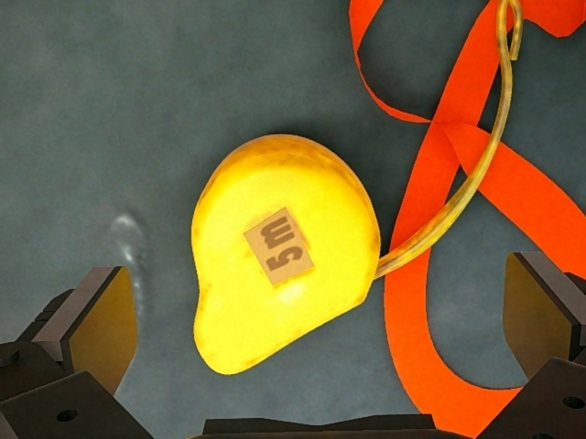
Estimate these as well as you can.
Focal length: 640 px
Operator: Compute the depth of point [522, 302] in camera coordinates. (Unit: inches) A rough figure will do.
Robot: Estimated at 5 in.
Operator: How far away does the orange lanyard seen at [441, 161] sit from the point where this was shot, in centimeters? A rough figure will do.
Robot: Its depth is about 25 cm.
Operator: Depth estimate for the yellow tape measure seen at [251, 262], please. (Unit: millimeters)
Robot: Around 234 mm.
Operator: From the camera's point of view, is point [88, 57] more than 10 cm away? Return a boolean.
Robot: True
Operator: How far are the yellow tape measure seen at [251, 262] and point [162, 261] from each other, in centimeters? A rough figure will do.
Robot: Approximately 6 cm.
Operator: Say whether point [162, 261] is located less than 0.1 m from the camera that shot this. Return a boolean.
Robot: False
